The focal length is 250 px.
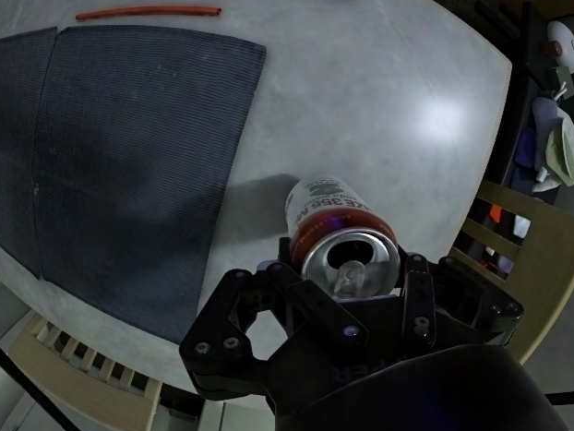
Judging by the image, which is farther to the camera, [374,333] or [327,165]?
[327,165]

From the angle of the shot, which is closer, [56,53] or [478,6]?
[56,53]

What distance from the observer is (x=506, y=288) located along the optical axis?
0.261m

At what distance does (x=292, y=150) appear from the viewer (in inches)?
10.15

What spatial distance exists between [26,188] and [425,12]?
0.643 metres

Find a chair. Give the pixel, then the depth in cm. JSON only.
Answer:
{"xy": [115, 401], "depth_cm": 34.2}

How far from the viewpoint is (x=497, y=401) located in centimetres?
2.3

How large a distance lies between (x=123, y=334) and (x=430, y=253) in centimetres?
51.6

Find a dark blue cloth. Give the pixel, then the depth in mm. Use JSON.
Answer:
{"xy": [122, 108], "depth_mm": 234}

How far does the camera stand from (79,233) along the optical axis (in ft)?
0.935

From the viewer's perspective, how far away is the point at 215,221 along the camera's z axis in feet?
0.914

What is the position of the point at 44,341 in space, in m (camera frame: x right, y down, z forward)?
(-0.606, 0.316, 0.360)

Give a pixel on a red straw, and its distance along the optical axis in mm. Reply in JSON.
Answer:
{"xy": [87, 15], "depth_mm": 181}

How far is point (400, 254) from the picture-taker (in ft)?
0.436

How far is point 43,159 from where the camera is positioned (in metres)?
0.247

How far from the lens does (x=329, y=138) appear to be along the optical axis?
254 mm

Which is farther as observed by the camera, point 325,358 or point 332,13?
point 332,13

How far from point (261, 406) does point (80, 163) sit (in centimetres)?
53.5

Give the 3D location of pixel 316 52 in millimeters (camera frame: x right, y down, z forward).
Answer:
(30, -171, 224)

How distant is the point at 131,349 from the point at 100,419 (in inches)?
8.22
